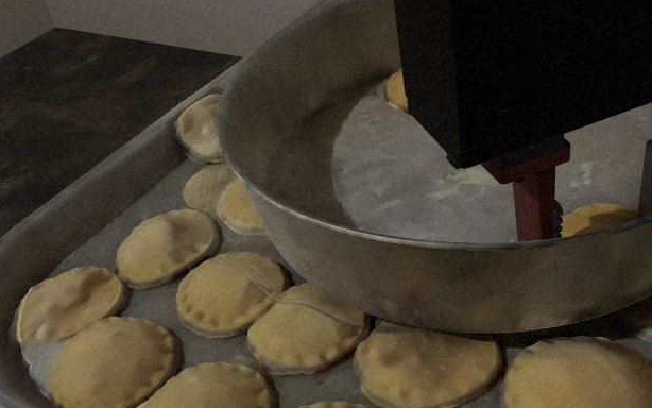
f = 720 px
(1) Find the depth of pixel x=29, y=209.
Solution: Approx. 1920 mm.
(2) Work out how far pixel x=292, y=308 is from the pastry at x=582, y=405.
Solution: Approx. 124 mm.
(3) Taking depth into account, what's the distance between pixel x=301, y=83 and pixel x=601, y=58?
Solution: Approx. 228 mm.
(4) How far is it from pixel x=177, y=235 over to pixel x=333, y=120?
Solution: Approx. 119 mm.
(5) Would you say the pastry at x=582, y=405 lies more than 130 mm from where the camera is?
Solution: Yes.
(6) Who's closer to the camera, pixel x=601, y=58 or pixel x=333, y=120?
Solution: Pixel x=601, y=58.
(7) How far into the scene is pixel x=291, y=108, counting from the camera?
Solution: Approx. 422 mm.
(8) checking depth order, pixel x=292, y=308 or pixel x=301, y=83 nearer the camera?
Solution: Pixel x=292, y=308.
